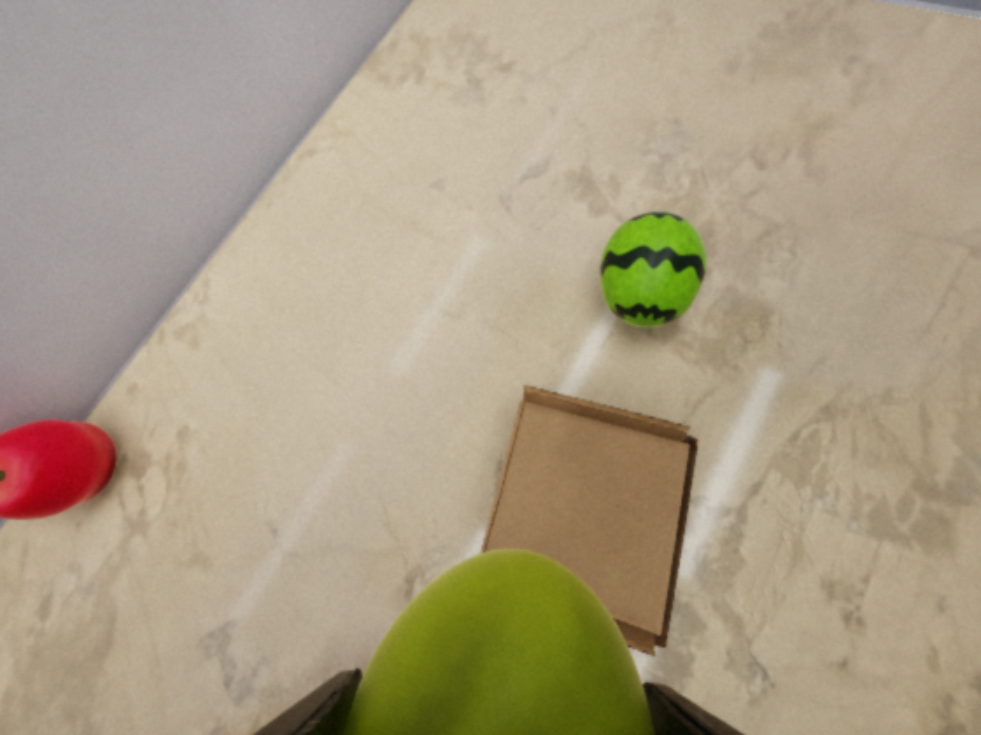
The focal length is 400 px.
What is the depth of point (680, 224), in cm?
26.4
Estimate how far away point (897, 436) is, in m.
0.263
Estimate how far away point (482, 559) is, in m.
0.099
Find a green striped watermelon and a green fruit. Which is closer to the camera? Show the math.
Green striped watermelon: at (643, 272), depth ≈ 26.0 cm
Green fruit: at (505, 727), depth ≈ 6.7 cm
Comparison: 6.7 < 26.0
Closer to the camera: green fruit
